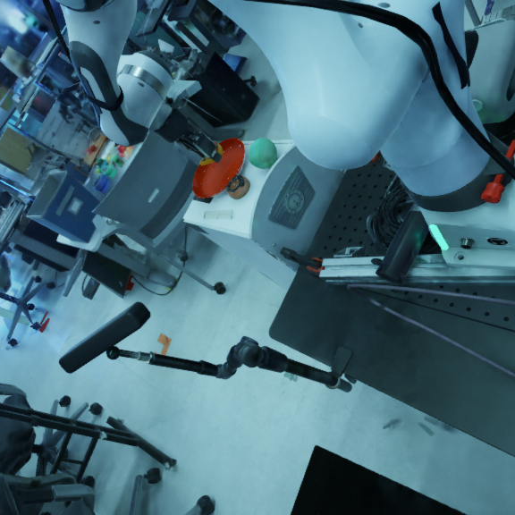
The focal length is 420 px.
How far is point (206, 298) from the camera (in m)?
2.256
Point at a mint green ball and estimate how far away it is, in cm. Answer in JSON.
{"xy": [257, 155], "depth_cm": 94.8}
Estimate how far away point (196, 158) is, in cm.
186.0
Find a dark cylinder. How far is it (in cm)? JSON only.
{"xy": [403, 255], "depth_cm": 68.0}
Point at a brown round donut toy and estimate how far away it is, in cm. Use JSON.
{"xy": [241, 182], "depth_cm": 99.5}
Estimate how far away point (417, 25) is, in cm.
33.6
